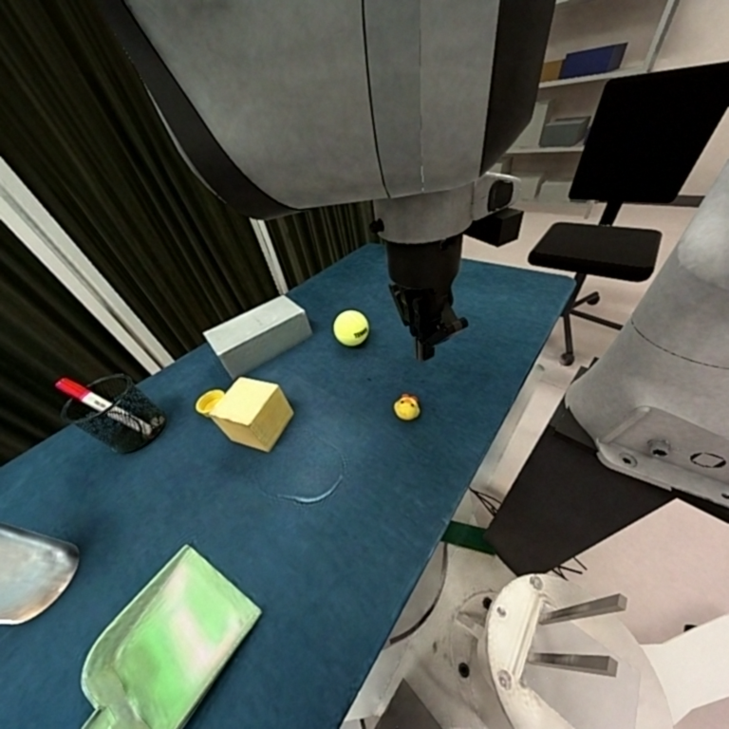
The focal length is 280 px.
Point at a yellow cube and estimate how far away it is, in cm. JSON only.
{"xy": [246, 420], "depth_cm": 36.3}
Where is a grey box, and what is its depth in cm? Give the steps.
Pixel: (249, 329)
Endpoints: (218, 356), (302, 309)
Size in pixels = sqrt((302 - 218)^2 + (356 - 309)^2) = 96 px
True size: about 17.7 cm
Distance from the camera = focal length * true size / size in pixels = 280 * 17.7 / 96 = 51.6 cm
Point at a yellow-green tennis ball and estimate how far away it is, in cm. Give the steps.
Pixel: (349, 324)
Endpoints: (334, 328), (368, 328)
Size in pixels = 368 - 334 = 34 px
True size: about 6.4 cm
Distance from the camera = focal length * true size / size in pixels = 280 * 6.4 / 34 = 52.7 cm
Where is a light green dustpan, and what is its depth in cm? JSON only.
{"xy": [195, 629], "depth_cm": 27.3}
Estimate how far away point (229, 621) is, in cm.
27.4
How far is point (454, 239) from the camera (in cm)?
24.4
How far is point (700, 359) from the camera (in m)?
0.24
